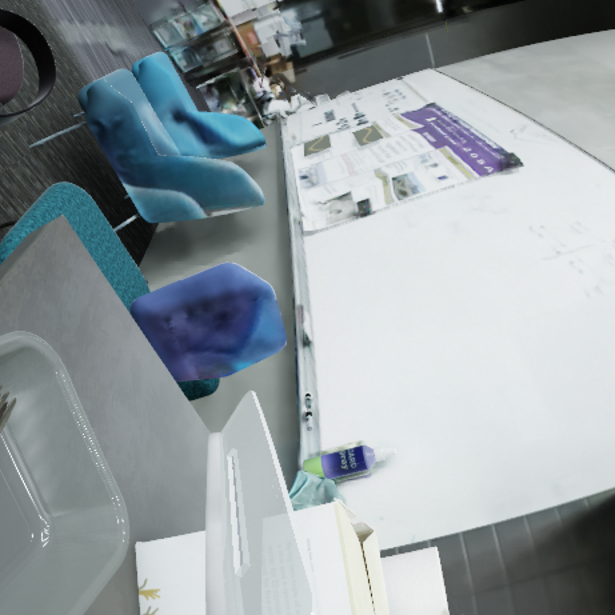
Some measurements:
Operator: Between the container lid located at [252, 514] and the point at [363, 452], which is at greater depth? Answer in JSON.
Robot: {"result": "point at [363, 452]"}
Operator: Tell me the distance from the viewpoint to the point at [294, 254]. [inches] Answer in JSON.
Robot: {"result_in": 73.1}
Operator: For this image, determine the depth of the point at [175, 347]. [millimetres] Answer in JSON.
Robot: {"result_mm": 969}
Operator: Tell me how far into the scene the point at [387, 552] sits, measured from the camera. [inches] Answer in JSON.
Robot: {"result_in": 27.5}
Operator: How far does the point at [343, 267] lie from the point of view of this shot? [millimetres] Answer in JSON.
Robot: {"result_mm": 1726}
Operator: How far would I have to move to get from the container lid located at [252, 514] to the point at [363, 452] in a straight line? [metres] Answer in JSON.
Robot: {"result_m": 0.934}
